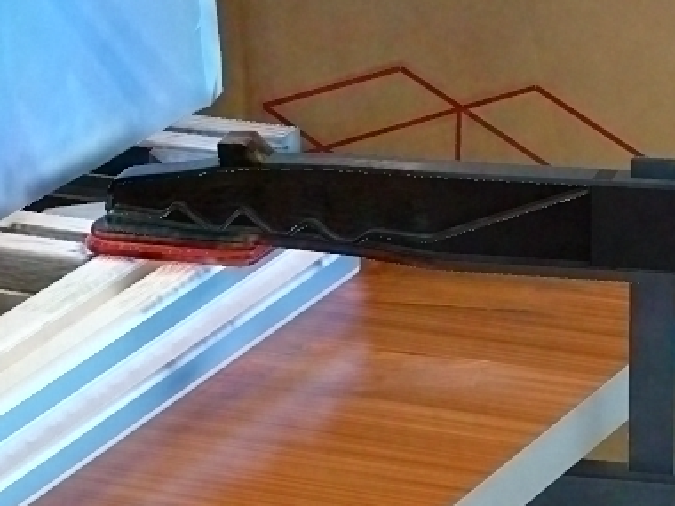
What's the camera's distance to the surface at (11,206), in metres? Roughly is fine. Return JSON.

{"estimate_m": 1.5}

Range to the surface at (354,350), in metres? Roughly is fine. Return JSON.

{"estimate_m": 1.5}

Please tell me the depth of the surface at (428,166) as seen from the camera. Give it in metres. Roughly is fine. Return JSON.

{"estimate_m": 1.4}

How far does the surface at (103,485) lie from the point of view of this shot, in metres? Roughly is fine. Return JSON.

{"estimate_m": 1.3}

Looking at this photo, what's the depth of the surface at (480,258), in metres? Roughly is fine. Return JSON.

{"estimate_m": 1.4}

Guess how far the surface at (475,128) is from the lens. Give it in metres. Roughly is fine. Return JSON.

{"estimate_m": 1.6}

